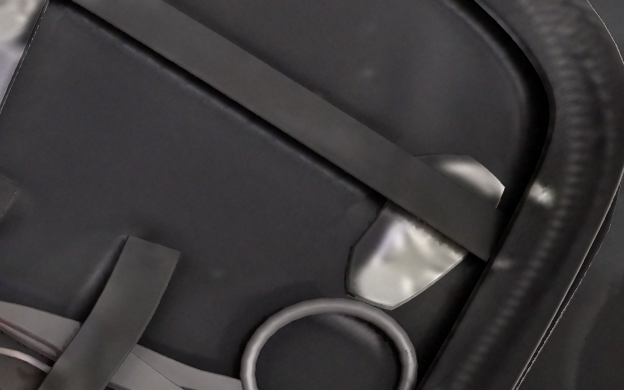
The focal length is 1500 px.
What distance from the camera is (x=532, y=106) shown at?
23.2cm

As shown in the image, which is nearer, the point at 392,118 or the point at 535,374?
the point at 392,118

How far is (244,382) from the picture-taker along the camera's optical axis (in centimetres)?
23.1

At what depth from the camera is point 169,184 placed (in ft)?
0.792

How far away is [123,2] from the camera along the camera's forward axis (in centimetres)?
24.2

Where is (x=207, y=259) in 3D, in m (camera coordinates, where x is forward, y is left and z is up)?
(0.238, 0.017, -0.010)

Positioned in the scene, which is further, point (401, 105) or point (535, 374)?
point (535, 374)

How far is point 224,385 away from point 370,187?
3.8 centimetres

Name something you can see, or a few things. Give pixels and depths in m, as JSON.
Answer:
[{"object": "small grey scissors", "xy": [141, 376], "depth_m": 0.233}]

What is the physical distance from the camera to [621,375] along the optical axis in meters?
0.303

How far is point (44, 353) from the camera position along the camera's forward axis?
0.239 meters

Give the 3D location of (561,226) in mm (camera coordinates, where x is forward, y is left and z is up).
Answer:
(218, -36, -5)

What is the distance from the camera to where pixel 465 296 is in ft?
0.754

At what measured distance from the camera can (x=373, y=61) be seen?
23.8 cm

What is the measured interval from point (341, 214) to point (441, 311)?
0.022m

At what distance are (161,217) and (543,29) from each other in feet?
0.221

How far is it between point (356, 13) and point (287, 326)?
51 millimetres
